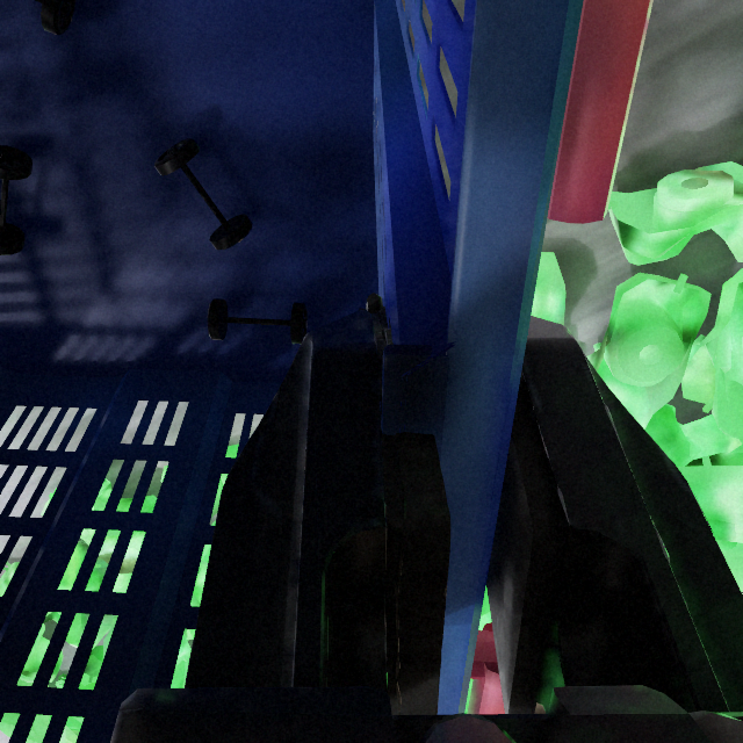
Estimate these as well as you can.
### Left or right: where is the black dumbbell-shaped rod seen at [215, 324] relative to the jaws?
left

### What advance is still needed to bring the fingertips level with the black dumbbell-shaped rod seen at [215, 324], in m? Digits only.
0.097

